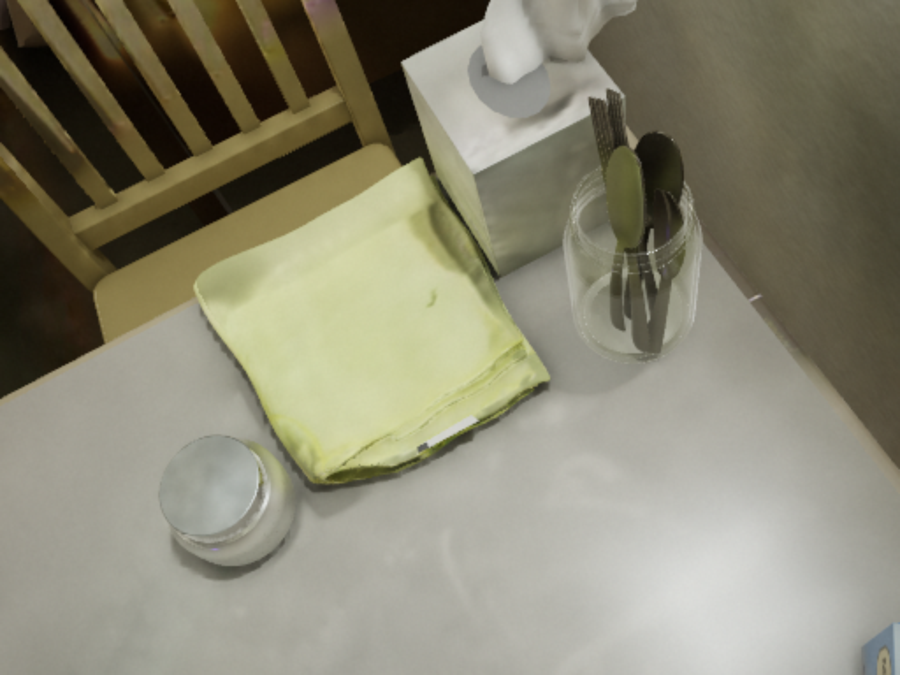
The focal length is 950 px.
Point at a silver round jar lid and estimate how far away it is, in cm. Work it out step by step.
Location: (188, 494)
Edge pixels: (174, 528), (252, 450)
Apparent span = sqrt((252 - 174)^2 + (528 - 450)^2) = 110 px
Real span: about 6.6 cm
Depth = focal length * real span / apparent span = 950 * 6.6 / 110 = 57.0 cm
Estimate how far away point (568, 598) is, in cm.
58.5
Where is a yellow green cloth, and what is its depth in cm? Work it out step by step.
Location: (382, 285)
Edge pixels: (258, 395), (488, 268)
Apparent span = sqrt((488 - 258)^2 + (395 - 268)^2) = 263 px
Real span: about 18.2 cm
Depth = focal length * real span / apparent span = 950 * 18.2 / 263 = 65.7 cm
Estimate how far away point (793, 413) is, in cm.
61.1
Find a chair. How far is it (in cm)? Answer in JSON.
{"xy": [150, 289], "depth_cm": 112.8}
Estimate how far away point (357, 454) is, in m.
0.622
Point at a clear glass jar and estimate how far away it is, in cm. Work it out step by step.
Location: (653, 320)
Edge pixels: (564, 259), (699, 274)
Apparent span = sqrt((699 - 564)^2 + (274 - 259)^2) = 136 px
Real span: about 8.1 cm
Depth = focal length * real span / apparent span = 950 * 8.1 / 136 = 56.6 cm
